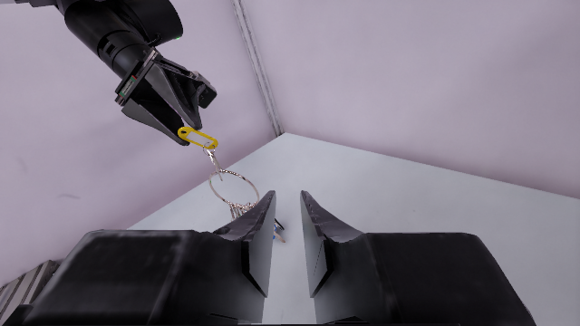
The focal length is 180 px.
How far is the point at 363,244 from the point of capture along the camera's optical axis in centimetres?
3.3

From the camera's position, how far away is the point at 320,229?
73 millimetres

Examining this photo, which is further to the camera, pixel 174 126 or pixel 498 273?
pixel 174 126

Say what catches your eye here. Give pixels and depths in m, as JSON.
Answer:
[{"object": "metal keyring", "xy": [250, 206], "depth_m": 0.298}]

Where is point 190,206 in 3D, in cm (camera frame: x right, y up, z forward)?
(-26.1, -11.3, 47.8)

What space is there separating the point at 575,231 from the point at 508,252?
8.5cm

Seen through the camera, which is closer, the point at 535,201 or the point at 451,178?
the point at 535,201

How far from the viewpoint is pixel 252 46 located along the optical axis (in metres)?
0.586

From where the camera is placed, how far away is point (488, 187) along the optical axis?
301 millimetres

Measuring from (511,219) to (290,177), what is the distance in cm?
37.8

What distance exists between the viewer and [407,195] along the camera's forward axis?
0.331 m

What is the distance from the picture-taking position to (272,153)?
602 millimetres

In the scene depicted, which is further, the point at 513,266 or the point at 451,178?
the point at 451,178

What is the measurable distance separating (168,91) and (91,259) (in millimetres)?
228

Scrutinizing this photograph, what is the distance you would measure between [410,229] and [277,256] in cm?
21.1

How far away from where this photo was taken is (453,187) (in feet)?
1.045

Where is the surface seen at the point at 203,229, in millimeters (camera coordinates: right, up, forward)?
(-188, -144, 394)

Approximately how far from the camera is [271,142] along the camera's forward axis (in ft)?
2.215
